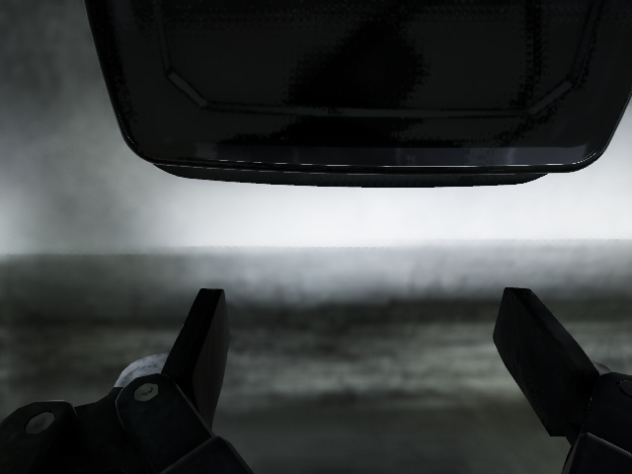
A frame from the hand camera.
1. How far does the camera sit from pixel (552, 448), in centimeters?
21 cm
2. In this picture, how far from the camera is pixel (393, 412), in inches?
9 in
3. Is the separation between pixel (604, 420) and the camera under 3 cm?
No
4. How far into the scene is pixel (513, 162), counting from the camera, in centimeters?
15 cm
